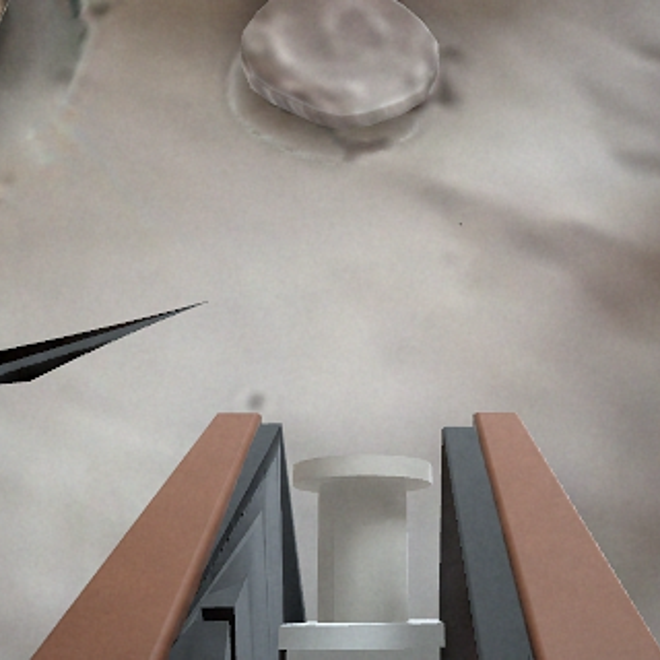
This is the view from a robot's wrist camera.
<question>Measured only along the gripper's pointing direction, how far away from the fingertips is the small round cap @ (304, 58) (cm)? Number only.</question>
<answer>7.5</answer>
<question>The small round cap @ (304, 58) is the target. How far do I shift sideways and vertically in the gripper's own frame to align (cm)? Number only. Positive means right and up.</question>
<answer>(-1.3, 4.8)</answer>
